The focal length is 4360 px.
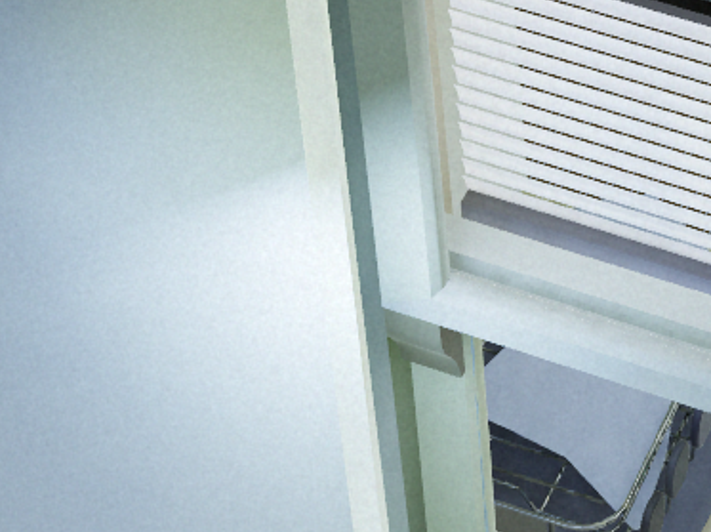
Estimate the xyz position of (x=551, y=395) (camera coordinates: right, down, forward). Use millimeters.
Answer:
(178, 117, 3962)

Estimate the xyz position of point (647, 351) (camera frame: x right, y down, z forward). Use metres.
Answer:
(0.209, 0.062, 3.142)

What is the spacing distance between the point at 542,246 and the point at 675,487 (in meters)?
0.681

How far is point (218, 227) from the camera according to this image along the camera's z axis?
3193 millimetres

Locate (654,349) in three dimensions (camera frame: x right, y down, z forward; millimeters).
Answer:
(215, 60, 3142)

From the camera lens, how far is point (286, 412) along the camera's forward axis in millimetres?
3333

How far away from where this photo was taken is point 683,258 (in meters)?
3.236

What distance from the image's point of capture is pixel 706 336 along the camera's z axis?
316.1 cm

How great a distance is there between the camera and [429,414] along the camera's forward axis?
338.7 centimetres

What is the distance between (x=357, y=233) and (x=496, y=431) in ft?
3.028

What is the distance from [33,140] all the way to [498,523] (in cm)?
79.8

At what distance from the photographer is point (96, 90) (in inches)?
123.41

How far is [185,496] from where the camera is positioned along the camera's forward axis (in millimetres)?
3489

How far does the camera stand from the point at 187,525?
3.520 m

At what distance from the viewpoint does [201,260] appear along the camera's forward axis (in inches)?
127.30
